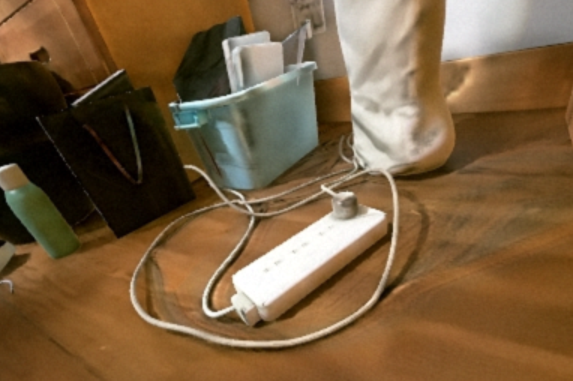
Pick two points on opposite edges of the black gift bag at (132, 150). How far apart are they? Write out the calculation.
True span ≈ 16.6 cm
Edge pixels: (76, 178), (169, 132)
Span in the image = √((169 - 76)² + (178 - 132)²) = 104 px
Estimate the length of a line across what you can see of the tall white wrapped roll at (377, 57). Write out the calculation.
True span ≈ 13.5 cm
Edge pixels: (343, 59), (440, 56)
Span in the image = √((440 - 343)² + (59 - 56)²) = 97 px
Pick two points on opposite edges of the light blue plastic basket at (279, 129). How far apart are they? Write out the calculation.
True span ≈ 27.7 cm
Edge pixels: (196, 151), (316, 115)
Span in the image = √((316 - 196)² + (151 - 115)²) = 125 px
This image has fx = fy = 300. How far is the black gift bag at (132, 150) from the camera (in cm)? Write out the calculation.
Distance from the camera = focal length × true span / span in the image = 300 × 16.6 / 104 = 47.9 cm
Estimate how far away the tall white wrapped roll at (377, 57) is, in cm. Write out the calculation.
Distance from the camera = focal length × true span / span in the image = 300 × 13.5 / 97 = 41.8 cm
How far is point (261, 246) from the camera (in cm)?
42.2
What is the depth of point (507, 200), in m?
0.389
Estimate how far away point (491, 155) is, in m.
0.501
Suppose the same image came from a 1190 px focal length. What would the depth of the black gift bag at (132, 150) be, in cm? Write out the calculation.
Distance from the camera = focal length × true span / span in the image = 1190 × 16.6 / 104 = 189.9 cm
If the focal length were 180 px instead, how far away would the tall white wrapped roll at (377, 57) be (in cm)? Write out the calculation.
Distance from the camera = focal length × true span / span in the image = 180 × 13.5 / 97 = 25.1 cm
